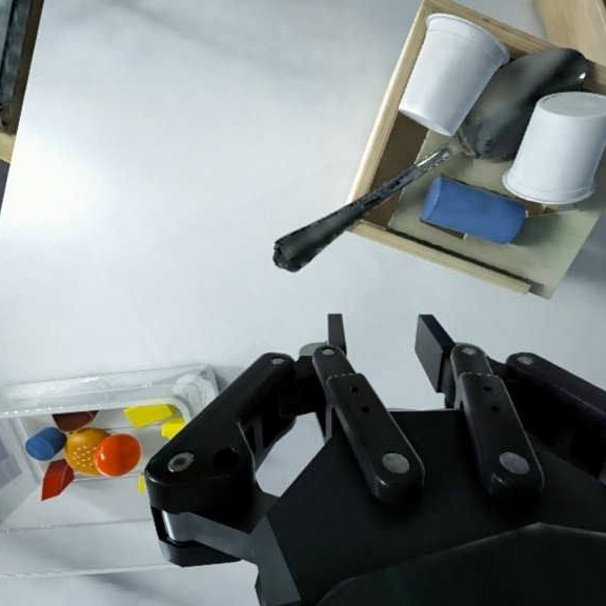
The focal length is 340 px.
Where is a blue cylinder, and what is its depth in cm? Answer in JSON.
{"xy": [496, 221], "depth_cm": 20.9}
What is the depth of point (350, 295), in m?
0.386
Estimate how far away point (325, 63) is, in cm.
32.3
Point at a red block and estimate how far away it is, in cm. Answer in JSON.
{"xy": [62, 477], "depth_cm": 43.4}
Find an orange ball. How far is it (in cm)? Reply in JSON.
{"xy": [122, 453], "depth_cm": 40.2}
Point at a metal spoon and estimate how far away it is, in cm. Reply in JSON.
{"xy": [510, 115], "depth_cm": 21.6}
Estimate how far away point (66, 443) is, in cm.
43.3
